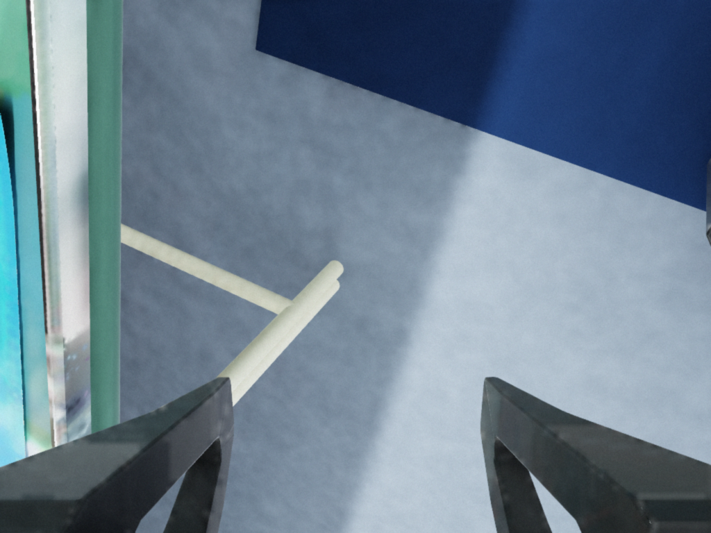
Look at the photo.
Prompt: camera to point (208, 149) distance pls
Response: Approximately 118.8 cm.

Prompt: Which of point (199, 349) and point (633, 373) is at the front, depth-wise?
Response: Point (633, 373).

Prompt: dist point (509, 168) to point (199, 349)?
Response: Approximately 75.8 cm.

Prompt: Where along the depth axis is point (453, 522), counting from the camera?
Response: Approximately 135.1 cm.

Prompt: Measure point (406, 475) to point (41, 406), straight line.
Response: Approximately 107.9 cm.

